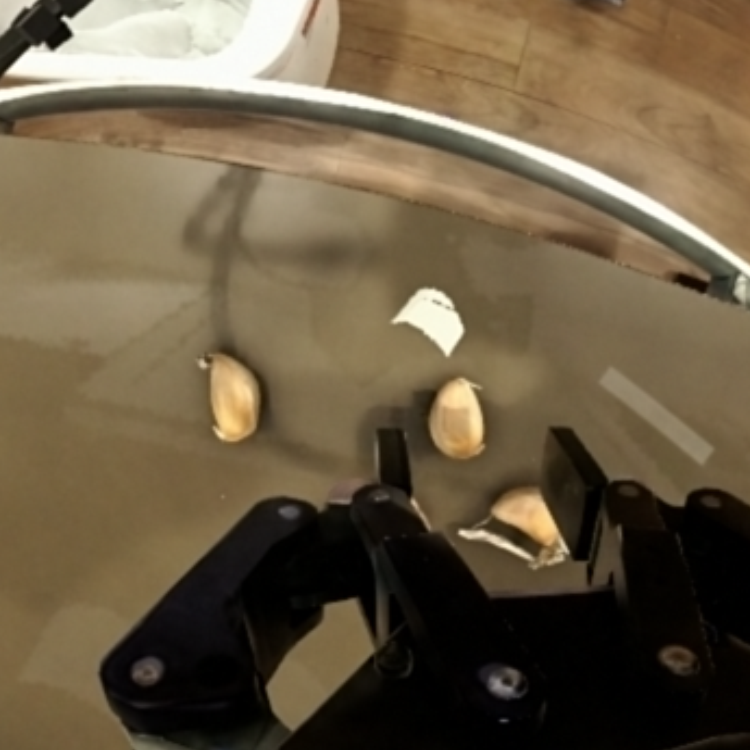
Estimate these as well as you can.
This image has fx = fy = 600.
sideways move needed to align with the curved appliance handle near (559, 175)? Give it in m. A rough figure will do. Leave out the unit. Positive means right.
0.07
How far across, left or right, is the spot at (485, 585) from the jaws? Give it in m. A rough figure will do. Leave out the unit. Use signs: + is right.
0.02
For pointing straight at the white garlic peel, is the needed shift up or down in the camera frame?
up
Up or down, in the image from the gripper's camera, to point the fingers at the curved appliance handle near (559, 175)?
up
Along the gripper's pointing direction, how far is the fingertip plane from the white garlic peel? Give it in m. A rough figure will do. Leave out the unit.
0.05
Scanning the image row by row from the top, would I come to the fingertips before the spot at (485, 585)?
yes
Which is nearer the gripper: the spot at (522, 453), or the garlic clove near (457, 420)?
garlic clove near (457, 420)
